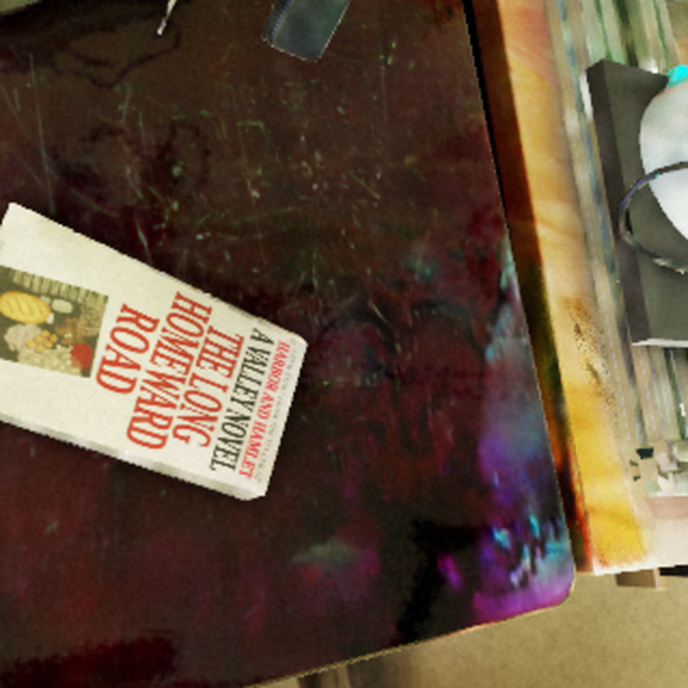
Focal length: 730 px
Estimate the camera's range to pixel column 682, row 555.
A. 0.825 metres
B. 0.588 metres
B. 0.588 metres
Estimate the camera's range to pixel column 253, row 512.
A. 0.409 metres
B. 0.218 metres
A. 0.409 metres
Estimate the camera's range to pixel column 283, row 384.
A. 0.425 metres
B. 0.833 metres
A. 0.425 metres
